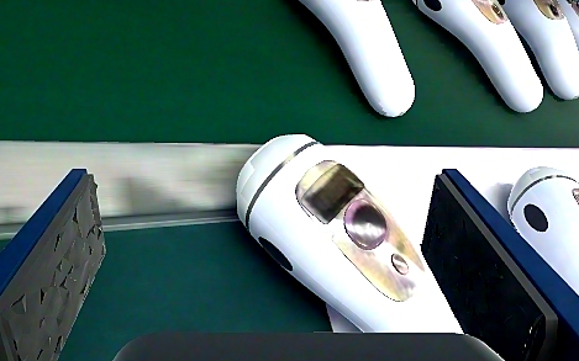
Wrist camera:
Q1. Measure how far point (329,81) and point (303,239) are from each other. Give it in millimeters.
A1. 188 mm

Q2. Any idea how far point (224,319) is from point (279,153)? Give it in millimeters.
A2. 89 mm

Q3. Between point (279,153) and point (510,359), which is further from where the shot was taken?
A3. point (279,153)

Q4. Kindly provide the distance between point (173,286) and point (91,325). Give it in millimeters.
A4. 42 mm

